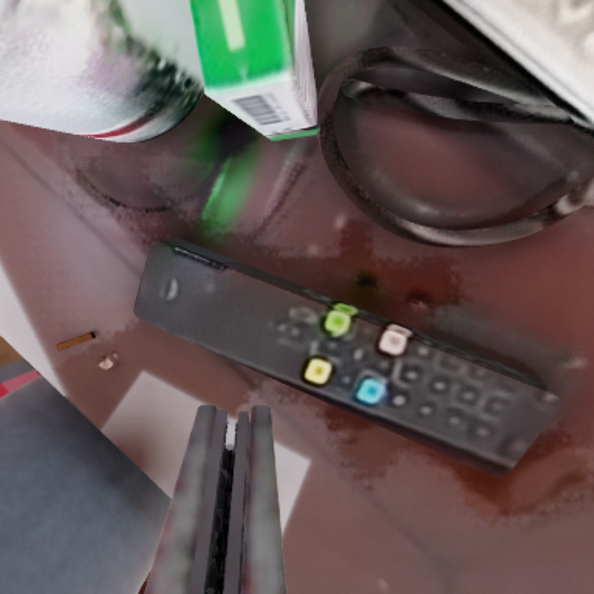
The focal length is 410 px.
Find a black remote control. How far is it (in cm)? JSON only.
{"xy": [367, 372], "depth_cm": 16.6}
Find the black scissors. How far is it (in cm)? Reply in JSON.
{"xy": [458, 70], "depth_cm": 13.8}
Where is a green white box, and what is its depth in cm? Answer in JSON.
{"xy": [276, 85], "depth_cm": 9.1}
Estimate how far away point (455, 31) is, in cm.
13.7
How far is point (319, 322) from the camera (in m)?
0.17
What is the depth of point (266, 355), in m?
0.17
